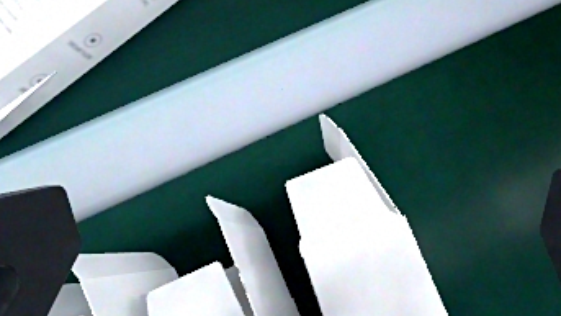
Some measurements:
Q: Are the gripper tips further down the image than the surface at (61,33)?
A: yes
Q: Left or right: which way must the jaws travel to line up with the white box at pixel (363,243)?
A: right
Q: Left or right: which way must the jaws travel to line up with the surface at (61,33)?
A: left
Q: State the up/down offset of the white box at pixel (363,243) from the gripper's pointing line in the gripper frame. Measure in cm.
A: down 3 cm
